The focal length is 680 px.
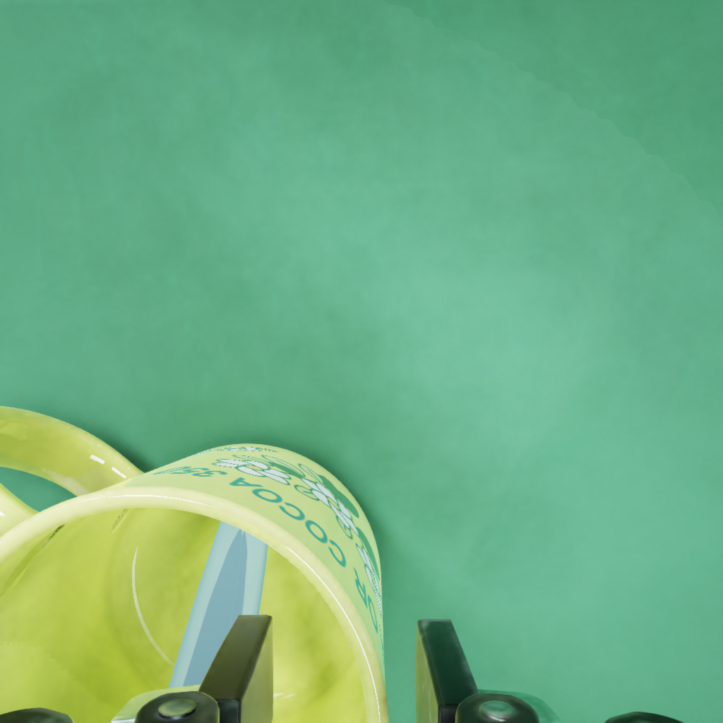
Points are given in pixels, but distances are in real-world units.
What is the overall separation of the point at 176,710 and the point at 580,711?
0.533 ft

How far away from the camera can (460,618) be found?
8.28 inches

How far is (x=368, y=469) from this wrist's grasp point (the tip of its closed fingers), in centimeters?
8.2

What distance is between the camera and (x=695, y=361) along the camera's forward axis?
213 millimetres

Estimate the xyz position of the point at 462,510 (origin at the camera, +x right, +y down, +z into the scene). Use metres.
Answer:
(0.031, 0.046, 0.211)

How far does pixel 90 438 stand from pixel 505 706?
143 mm

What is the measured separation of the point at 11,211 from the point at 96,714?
5.99 inches

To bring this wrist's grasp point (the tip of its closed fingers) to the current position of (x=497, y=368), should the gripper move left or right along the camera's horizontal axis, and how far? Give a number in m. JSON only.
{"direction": "right", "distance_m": 0.046}

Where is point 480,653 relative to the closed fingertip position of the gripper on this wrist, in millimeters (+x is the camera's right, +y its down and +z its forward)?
(40, 29, 73)

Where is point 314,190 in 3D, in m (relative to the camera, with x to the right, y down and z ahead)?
(-0.015, -0.054, 0.217)

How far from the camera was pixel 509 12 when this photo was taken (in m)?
0.217

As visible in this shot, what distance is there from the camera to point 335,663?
0.205 m

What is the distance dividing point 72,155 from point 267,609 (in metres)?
0.156

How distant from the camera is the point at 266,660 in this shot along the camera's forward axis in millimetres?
127

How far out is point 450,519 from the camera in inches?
8.33

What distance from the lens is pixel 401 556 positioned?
0.212 metres

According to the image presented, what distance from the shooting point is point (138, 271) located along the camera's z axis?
217 mm

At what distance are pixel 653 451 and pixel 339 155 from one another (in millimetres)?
135

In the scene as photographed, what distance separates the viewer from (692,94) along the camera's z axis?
8.36 inches

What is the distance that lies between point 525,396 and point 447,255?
50mm

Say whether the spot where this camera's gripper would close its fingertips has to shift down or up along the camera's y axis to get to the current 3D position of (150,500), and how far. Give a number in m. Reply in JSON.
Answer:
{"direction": "up", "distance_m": 0.037}

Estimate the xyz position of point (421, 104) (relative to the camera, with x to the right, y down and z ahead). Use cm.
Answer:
(1.9, -8.2, 21.7)
